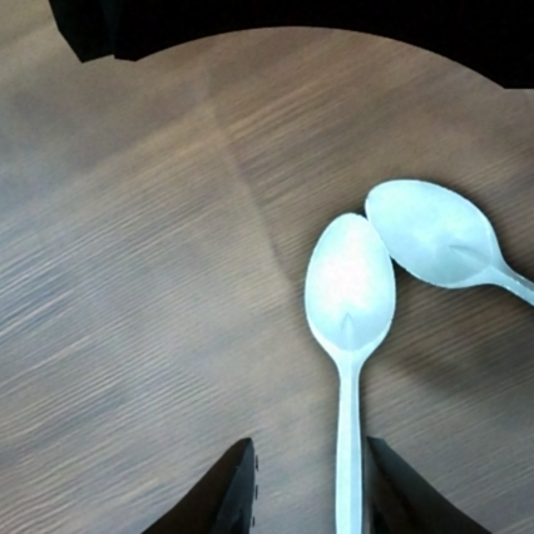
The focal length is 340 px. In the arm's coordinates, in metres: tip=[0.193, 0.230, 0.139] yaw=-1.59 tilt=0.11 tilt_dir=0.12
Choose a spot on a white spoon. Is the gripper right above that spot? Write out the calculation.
White spoon: pixel (463, 256)
Going straight down, the gripper lands at: (308, 361)
Offset right in the picture ≈ 0.066 m
Offset up in the picture ≈ 0.048 m
Picture right, in the arm's axes = (cos(yaw), sin(yaw)) = (cos(-1.59), sin(-1.59)) = (-0.019, -1.000)
Picture up, in the arm's axes = (-sin(yaw), cos(yaw)) = (1.000, -0.019)
Move = offset right · picture right + offset up · picture up = 0.066 · (-0.019, -1.000) + 0.048 · (1.000, -0.019) = (0.047, -0.067) m
New position = tip + move = (0.193, 0.230) + (0.047, -0.067) = (0.240, 0.163) m
Length of the move = √(0.047² + (-0.067)²) = 0.082 m
Lined up (within 0.02 m)? 0.082 ≥ 0.02, so no
